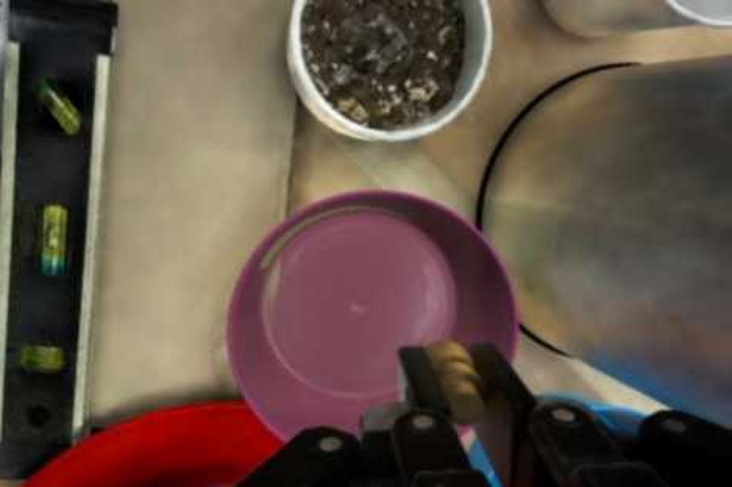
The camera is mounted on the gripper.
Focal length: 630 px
What's the along-axis gap between the gripper tips and the white round container at 475,49? (in mm) Reply in plain English.
Answer: About 118 millimetres along the axis.
Which way is the white round container at 475,49 from the fingertips, left or right, and how far? (in mm) Reply in plain English.
Answer: It comes to 33 millimetres right.
From the gripper's perspective, how far above or below its aim is the white round container at 475,49? (in mm) Reply in plain English.
Answer: A correction of 89 millimetres up.
